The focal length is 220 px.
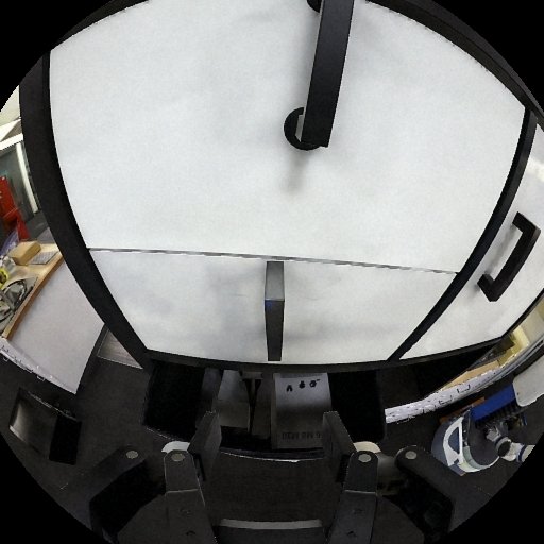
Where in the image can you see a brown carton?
(30,250)

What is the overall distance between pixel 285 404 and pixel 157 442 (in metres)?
1.254

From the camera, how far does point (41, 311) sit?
0.767 m

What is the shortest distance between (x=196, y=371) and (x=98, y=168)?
458mm

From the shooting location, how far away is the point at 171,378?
301 millimetres

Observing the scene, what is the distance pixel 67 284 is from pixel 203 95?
1.668 m

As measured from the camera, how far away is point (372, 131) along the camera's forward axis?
3.39 inches

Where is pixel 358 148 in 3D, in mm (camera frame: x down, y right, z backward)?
(-64, 45, -93)

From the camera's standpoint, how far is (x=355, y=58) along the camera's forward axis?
61 millimetres

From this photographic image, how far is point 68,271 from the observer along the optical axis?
102.7 cm

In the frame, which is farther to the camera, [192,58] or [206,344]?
[206,344]

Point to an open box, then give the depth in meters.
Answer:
(233, 398), 0.378 meters

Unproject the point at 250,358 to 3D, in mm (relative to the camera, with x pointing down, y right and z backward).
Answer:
(103, -26, -244)

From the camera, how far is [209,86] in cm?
7.3

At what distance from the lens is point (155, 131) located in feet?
0.280

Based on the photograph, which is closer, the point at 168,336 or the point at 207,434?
the point at 207,434

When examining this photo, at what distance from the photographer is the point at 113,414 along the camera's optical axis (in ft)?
3.301

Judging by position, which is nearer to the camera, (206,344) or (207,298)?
(207,298)

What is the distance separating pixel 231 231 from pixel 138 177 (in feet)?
0.218
